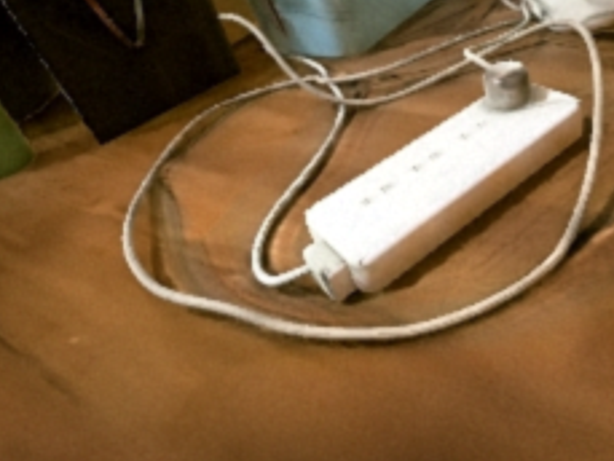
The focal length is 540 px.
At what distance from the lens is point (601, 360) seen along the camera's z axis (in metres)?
0.239

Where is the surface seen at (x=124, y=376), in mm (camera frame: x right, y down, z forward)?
(-94, 74, 341)

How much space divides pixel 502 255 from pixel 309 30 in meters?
0.359

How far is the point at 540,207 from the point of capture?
0.316m

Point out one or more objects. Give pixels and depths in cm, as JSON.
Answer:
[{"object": "white power strip", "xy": [392, 196], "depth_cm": 32.6}]

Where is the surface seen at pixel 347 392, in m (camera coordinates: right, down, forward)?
(0.023, 0.074, 0.279)

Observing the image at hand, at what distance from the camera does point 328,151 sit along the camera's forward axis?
0.441 m

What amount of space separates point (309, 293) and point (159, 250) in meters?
0.135

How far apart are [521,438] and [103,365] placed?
23.5 cm

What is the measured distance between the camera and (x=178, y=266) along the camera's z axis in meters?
0.396

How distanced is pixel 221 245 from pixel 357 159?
117 millimetres

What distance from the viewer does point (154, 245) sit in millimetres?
424

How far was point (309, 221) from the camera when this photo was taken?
338mm

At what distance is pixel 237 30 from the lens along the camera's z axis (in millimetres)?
685

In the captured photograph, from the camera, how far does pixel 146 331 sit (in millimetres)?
361
